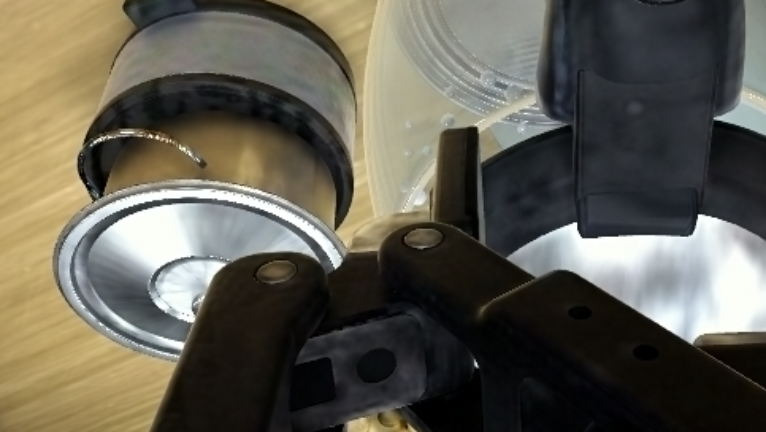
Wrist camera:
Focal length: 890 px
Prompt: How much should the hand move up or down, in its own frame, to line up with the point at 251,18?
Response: 0.05 m down.

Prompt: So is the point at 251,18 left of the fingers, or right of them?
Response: Left.

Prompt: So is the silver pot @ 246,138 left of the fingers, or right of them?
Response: Left.

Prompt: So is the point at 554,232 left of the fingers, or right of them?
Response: Left.

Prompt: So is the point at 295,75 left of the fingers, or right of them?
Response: Left.

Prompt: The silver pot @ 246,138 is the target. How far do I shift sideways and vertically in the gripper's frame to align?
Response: 0.14 m to the left / 0.08 m down.

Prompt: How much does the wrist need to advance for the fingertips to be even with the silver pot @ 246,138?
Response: Around 0.19 m.

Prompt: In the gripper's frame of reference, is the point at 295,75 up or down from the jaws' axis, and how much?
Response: 0.07 m down.

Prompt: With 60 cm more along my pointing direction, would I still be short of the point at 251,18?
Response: No.

